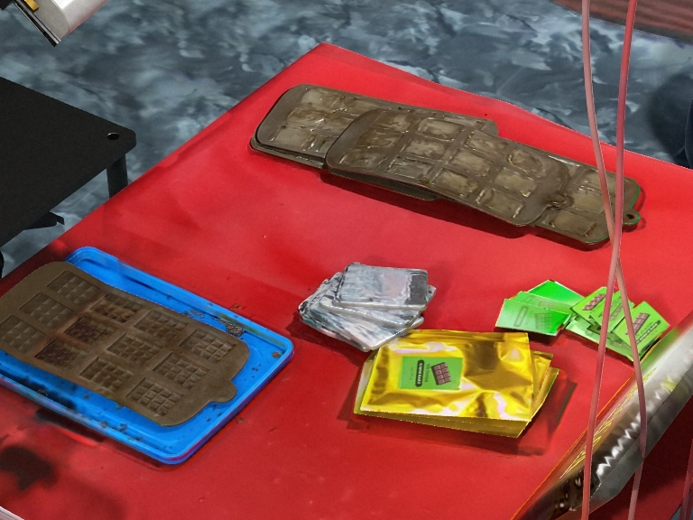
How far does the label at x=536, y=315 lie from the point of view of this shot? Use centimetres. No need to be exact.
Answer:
141
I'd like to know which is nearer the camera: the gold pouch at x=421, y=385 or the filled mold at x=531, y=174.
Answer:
gold pouch
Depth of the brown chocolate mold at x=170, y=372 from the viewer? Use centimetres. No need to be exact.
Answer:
135
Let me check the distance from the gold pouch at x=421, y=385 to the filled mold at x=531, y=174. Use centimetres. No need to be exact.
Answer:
30
